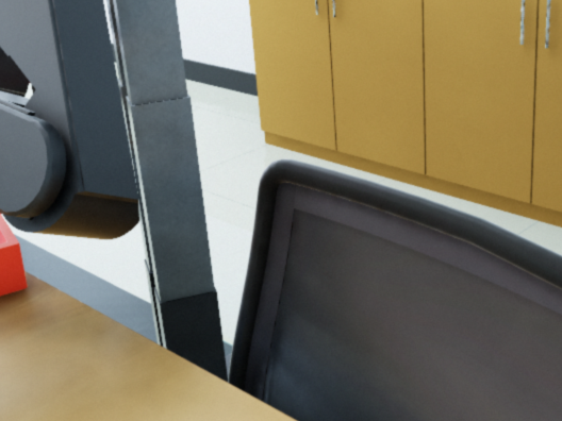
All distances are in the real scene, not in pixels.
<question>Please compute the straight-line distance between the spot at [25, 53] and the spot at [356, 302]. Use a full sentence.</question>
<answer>The actual distance between the spot at [25, 53] and the spot at [356, 302] is close to 35.6 cm.</answer>
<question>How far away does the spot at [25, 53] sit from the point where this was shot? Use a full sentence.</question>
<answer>The spot at [25, 53] is at a depth of 76.3 cm.</answer>
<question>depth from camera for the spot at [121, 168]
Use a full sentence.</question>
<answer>The range from the camera to the spot at [121, 168] is 75.8 cm.</answer>
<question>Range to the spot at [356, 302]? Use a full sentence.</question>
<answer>The spot at [356, 302] appears at a camera distance of 81.8 cm.</answer>
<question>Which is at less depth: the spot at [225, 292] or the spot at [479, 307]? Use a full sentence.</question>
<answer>Of the two, the spot at [225, 292] and the spot at [479, 307], the one nearest the camera is the spot at [479, 307].</answer>
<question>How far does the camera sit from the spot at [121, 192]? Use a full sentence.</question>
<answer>From the lens, the spot at [121, 192] is about 74.9 cm away.</answer>
